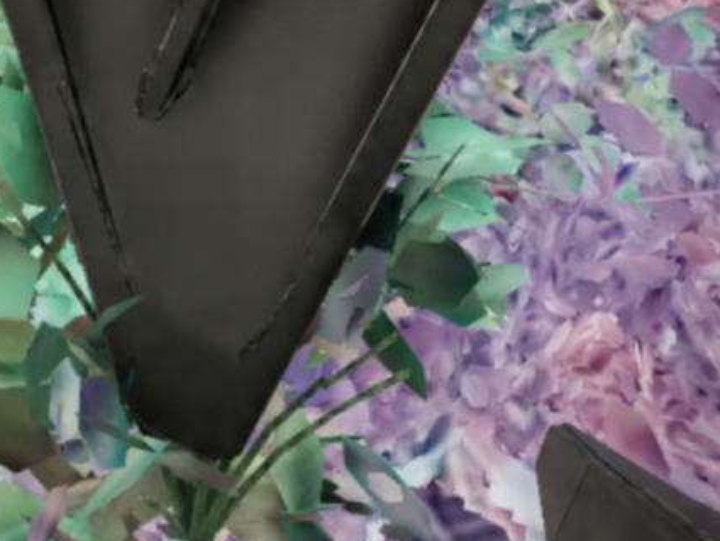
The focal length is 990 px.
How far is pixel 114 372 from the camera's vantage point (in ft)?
0.33

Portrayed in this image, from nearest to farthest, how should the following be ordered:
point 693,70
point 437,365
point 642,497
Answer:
1. point 642,497
2. point 437,365
3. point 693,70

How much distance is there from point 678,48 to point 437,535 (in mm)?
160

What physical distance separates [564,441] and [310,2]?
7.3 centimetres

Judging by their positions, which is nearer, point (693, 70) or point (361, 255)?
point (361, 255)

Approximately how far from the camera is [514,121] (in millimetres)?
424

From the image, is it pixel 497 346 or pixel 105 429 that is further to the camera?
pixel 497 346

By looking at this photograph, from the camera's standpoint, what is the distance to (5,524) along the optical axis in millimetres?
123

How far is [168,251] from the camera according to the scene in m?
0.10

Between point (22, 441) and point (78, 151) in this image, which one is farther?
point (22, 441)

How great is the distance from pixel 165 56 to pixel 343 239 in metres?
0.03

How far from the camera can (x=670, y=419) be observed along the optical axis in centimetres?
34.0

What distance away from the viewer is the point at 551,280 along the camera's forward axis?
369mm

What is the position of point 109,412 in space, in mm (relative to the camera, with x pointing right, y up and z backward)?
(-24, -14, -95)

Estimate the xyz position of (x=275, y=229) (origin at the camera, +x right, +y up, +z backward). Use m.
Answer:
(-0.008, 0.004, -0.097)

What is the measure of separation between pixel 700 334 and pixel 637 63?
10.9 centimetres

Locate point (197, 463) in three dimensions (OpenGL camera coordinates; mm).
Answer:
(-20, -23, -118)

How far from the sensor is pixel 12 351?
10.6cm

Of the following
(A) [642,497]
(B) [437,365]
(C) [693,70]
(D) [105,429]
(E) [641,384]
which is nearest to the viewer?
(D) [105,429]

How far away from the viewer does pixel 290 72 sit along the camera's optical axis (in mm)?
96

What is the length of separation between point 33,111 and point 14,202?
0.038ft

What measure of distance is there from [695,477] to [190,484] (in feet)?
0.73

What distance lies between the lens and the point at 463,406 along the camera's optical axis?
0.31 metres
